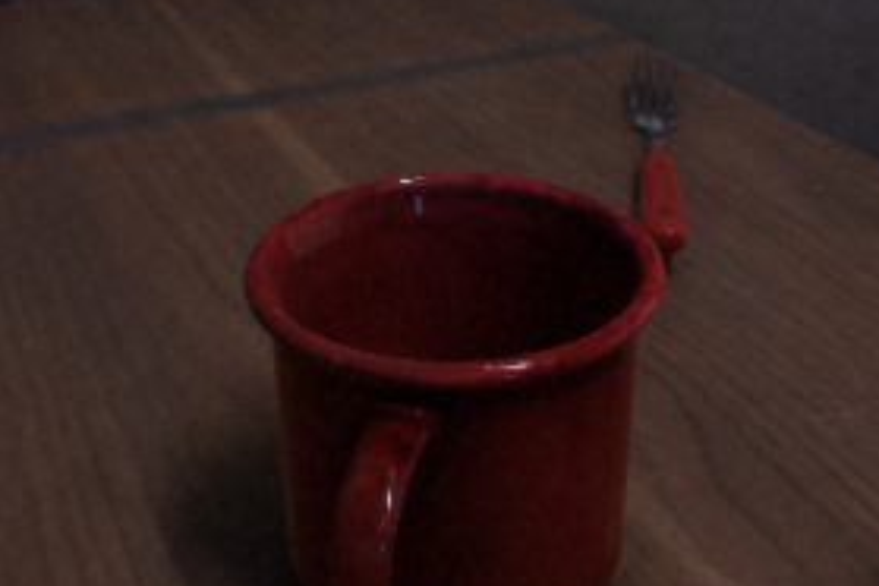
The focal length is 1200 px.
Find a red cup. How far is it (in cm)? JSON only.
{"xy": [448, 407], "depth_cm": 23.3}
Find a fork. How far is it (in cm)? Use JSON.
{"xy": [656, 190], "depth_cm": 45.1}
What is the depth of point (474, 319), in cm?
31.6
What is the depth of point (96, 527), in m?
0.300
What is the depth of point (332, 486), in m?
0.251
